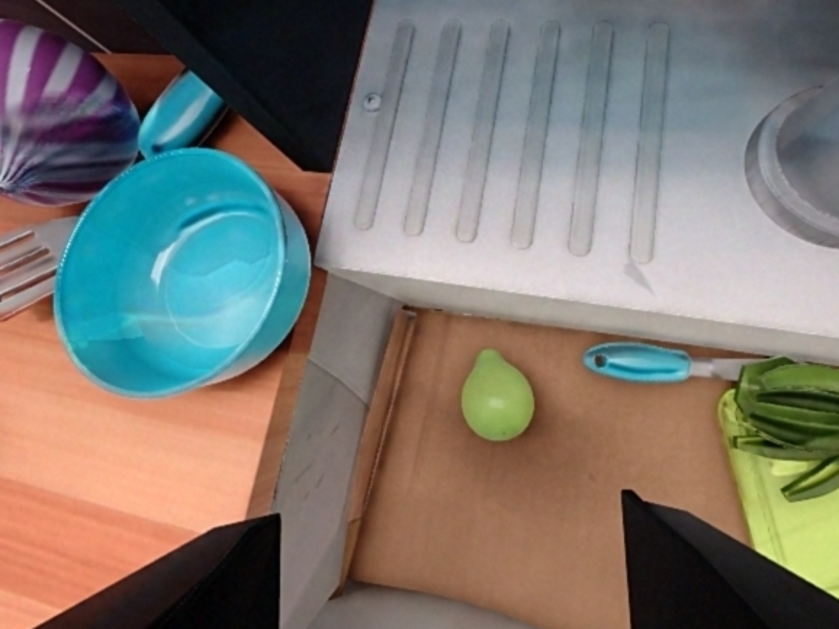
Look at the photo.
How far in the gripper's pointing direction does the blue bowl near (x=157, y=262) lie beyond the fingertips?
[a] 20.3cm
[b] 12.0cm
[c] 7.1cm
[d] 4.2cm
[c] 7.1cm

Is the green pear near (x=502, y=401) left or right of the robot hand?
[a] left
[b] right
[b] right

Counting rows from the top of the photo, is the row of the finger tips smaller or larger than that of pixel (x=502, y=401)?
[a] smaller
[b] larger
[b] larger

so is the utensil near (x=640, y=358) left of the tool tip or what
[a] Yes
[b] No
[b] No

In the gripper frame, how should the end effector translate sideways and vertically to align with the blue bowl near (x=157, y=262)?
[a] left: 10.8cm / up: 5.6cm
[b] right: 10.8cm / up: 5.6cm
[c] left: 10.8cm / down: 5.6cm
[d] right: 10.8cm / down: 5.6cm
[a] left: 10.8cm / up: 5.6cm

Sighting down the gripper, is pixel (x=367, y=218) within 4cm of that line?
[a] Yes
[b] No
[b] No

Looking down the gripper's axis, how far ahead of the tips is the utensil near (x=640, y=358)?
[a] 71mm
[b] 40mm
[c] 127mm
[c] 127mm

